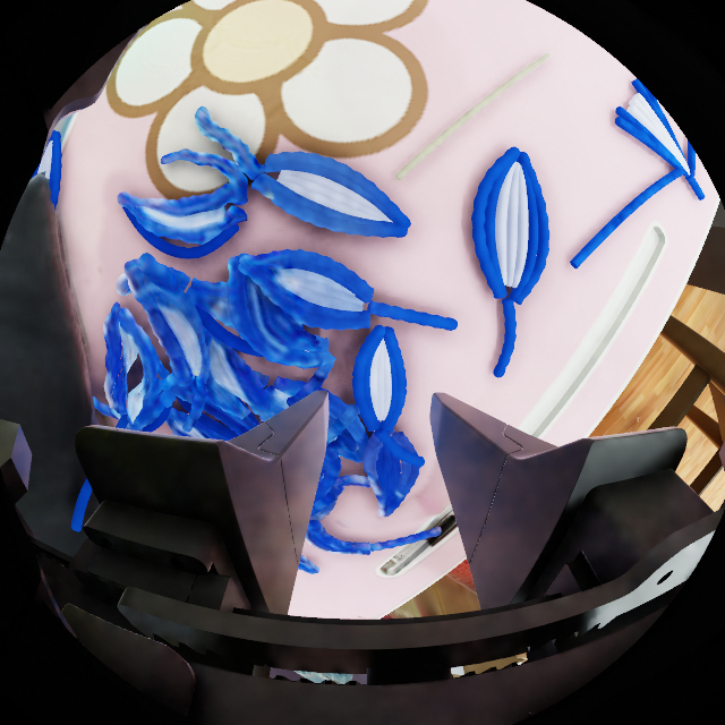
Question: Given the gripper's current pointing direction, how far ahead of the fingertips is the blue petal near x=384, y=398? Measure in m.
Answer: ~0.03 m

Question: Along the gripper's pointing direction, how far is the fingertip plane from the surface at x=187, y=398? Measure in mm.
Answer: ~42 mm

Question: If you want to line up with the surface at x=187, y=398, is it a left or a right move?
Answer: left

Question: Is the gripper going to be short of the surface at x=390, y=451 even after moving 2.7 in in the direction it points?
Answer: no

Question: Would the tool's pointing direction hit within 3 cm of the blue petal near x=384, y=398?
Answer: yes

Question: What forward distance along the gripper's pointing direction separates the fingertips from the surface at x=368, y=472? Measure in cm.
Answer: ~3 cm

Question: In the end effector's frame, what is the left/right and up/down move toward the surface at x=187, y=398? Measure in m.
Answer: left 0.10 m, down 0.02 m

